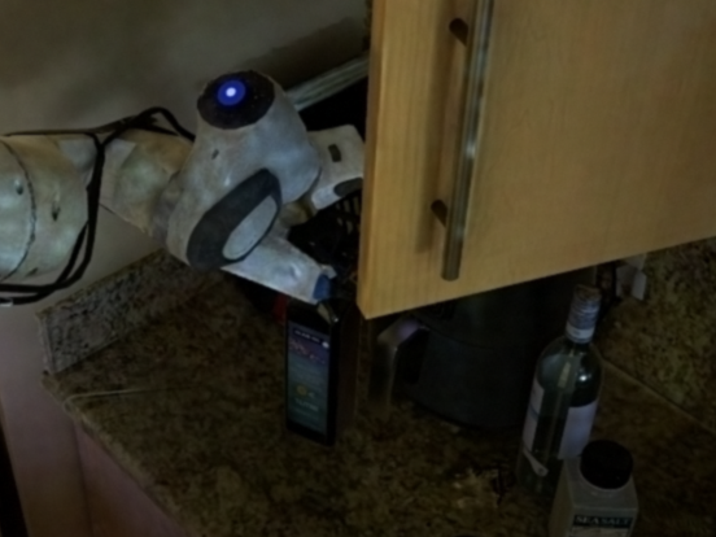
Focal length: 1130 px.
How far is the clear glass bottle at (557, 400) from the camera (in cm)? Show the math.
Physical size: about 7.4 cm
Endpoints: (530, 394), (595, 410)
Size in the image = sqrt((595 - 530)^2 + (410 - 394)^2) = 67 px
Distance = focal length * physical size / size in the image = 1130 * 7.4 / 67 = 124.8 cm
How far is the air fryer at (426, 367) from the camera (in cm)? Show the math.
Physical size: about 18.4 cm
Endpoints: (372, 365), (523, 371)
Size in the image = sqrt((523 - 372)^2 + (371 - 365)^2) = 151 px
Distance = focal length * physical size / size in the image = 1130 * 18.4 / 151 = 137.7 cm
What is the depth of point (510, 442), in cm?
145.6
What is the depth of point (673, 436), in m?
1.46
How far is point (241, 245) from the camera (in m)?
1.03
